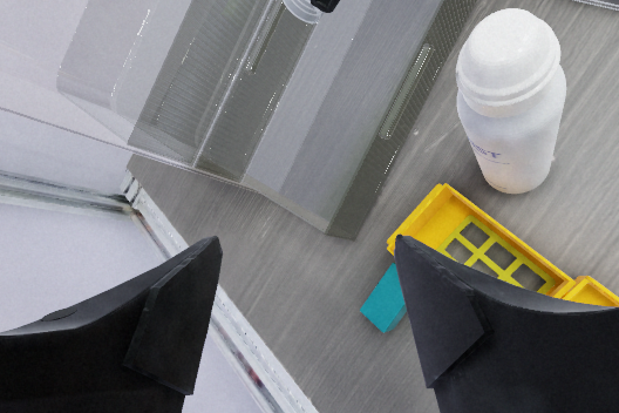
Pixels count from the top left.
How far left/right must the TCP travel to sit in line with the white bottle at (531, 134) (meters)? 0.096 to the right
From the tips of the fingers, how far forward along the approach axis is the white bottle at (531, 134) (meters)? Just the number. 0.026
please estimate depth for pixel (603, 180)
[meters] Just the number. 0.216
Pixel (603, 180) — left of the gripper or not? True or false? False
